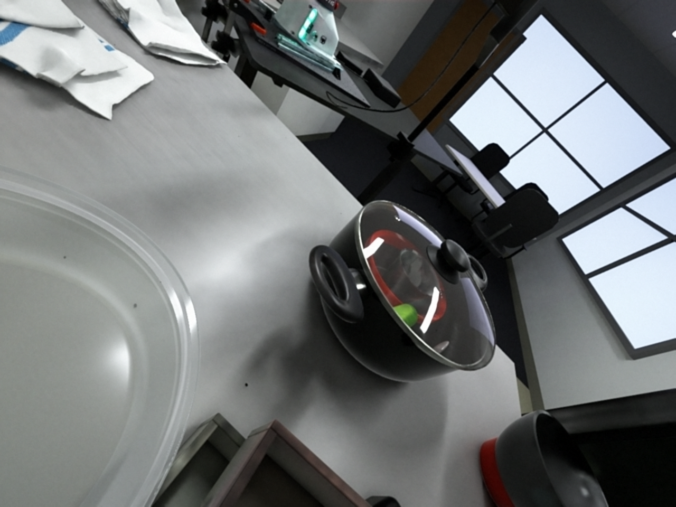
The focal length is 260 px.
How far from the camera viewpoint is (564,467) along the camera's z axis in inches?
14.03

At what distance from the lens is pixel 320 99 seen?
0.740 m

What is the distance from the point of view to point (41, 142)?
26.1 cm

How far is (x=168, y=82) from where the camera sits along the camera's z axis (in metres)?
0.434

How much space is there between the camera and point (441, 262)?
1.045 ft

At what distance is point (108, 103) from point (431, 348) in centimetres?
47.1

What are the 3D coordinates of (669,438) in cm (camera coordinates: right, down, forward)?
(47.8, 26.6, 37.8)

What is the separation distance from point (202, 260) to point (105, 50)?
13.35 inches

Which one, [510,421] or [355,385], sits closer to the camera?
[355,385]

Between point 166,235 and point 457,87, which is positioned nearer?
point 166,235

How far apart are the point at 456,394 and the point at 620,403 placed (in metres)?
0.301

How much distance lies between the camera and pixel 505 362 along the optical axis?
22.51 inches

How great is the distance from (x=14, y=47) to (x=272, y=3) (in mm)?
1341

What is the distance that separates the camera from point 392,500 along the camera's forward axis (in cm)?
23.1

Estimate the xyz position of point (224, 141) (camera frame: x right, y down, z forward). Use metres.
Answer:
(-0.187, -0.184, 0.433)

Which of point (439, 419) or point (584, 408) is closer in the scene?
point (439, 419)

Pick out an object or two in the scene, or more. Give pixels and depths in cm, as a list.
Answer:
- black pot (358,297): 24.7 cm
- white folded towel (162,33): 47.5 cm
- glass pot lid (415,256): 30.9 cm

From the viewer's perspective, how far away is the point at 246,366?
0.255 metres
